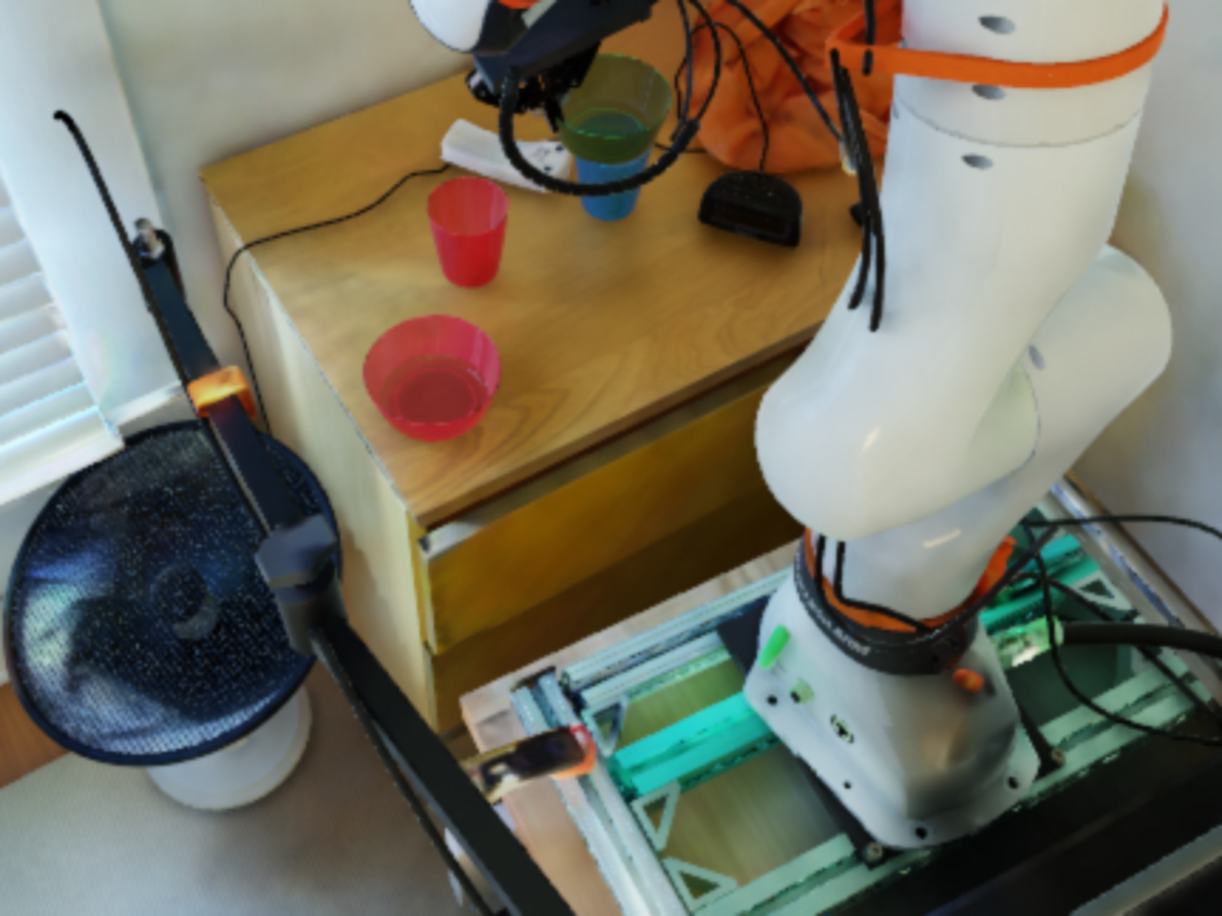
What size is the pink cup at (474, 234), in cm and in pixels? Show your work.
Physical size: about 10.1 cm
Edge pixels: (460, 178), (486, 283)
Apparent size = sqrt((486 - 460)^2 + (283 - 178)^2) = 108 px
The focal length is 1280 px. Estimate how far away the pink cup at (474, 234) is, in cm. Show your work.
Depth = focal length * physical size / apparent size = 1280 * 10.1 / 108 = 119.7 cm
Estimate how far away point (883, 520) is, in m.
0.667
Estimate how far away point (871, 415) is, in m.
0.646
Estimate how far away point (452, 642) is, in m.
1.254
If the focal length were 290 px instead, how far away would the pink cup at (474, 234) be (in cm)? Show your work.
Depth = focal length * physical size / apparent size = 290 * 10.1 / 108 = 27.1 cm
